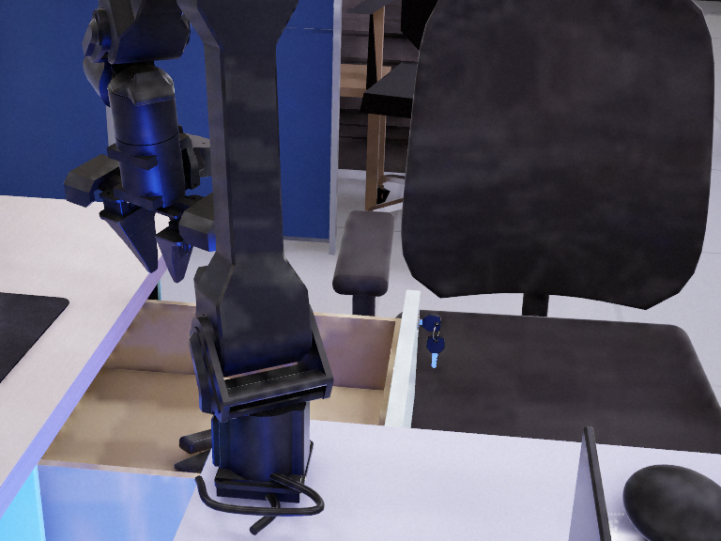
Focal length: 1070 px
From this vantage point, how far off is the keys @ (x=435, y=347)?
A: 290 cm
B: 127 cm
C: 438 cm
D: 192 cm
B
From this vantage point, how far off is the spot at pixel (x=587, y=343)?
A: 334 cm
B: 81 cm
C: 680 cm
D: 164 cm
D
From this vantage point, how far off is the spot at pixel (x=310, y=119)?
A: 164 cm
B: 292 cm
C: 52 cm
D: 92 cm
B
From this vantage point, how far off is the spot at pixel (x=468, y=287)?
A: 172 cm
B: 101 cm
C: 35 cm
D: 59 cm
A
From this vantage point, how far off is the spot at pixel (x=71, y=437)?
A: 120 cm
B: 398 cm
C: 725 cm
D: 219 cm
A
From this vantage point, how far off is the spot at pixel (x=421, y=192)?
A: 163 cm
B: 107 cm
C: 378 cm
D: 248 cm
A
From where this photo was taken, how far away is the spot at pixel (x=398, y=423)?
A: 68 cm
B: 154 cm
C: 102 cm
C
